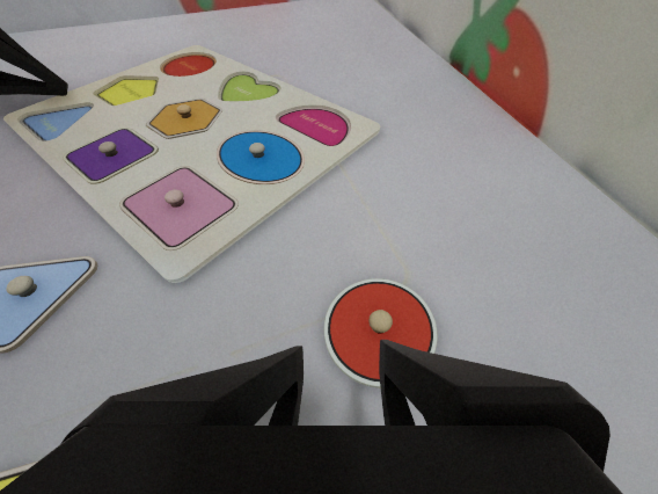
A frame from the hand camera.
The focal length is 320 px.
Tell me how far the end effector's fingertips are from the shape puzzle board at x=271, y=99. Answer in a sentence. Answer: The Euclidean distance from the gripper fingertips to the shape puzzle board at x=271, y=99 is 12.2in.
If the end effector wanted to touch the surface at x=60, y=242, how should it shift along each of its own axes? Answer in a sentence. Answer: Reaching the surface at x=60, y=242 means the fingers travel 8.0in to the left, 1.0in up and 4.5in forward.
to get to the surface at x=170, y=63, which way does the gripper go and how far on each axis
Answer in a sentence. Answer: In gripper coordinates, the offset from the fingertips to the surface at x=170, y=63 is 8.6in to the left, 8.6in up and 12.8in forward.
